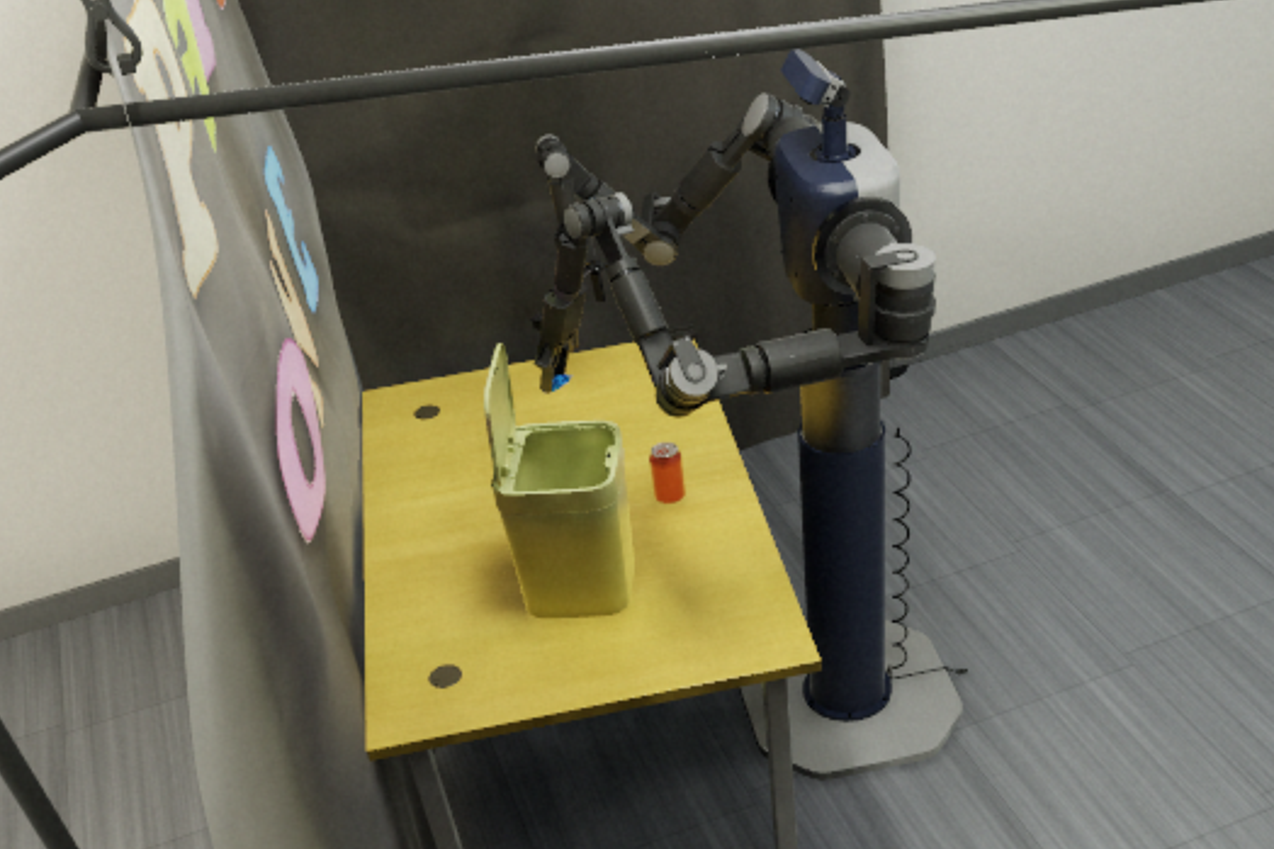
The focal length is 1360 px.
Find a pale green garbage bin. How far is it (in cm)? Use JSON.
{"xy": [543, 495], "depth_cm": 228.7}
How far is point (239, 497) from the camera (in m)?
1.669
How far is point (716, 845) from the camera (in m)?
3.006
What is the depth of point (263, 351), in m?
1.898
